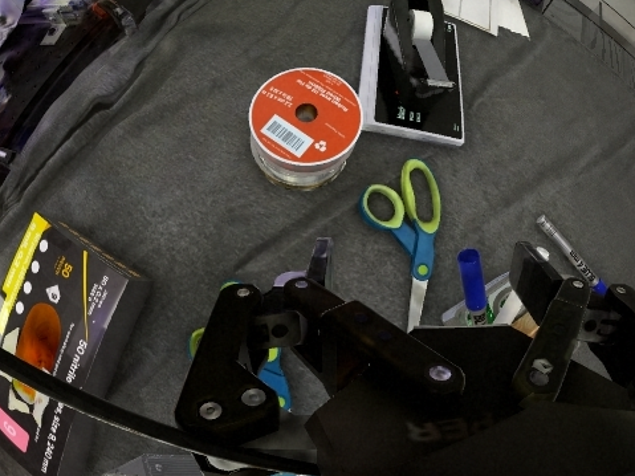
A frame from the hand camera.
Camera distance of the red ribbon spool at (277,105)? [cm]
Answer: 29.3 cm
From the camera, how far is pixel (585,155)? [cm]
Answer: 39.0 cm
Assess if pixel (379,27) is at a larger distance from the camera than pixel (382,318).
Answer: Yep
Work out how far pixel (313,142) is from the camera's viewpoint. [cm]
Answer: 28.8 cm
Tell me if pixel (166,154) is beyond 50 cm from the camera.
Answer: Nope
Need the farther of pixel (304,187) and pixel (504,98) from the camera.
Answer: Pixel (504,98)
